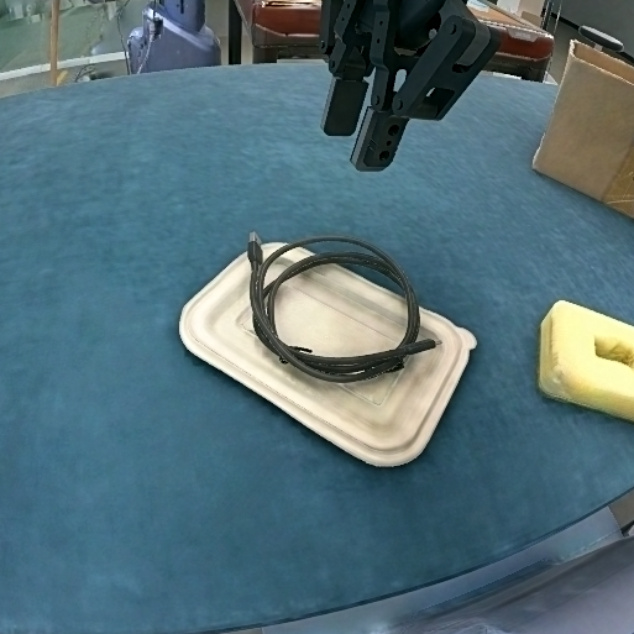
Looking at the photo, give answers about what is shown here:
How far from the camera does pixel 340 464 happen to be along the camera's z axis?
0.852ft

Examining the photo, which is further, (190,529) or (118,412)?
(118,412)

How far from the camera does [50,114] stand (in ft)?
1.666

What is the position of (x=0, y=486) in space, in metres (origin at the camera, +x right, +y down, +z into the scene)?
(-0.189, 0.105, 0.218)

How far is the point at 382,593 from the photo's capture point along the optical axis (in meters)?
0.213

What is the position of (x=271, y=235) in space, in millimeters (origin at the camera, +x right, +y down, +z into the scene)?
(-38, -69, 380)

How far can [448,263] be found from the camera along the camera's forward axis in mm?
380

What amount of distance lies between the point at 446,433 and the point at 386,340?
77 mm

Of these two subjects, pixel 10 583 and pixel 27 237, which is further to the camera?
pixel 27 237

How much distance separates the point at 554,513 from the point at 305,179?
0.362m

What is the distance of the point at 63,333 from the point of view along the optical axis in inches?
11.61

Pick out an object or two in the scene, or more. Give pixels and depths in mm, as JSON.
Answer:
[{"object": "black cable", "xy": [266, 325], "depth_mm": 297}, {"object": "yellow foam block", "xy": [614, 375], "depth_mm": 278}, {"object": "cardboard box", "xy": [623, 130], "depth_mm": 411}]

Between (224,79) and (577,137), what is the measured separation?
1.592ft

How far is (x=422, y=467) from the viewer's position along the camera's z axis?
0.860 feet

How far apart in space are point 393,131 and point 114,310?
22.8 cm

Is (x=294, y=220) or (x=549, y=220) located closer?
(x=294, y=220)

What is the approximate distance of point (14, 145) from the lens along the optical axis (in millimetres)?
454

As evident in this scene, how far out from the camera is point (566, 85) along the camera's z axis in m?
0.416
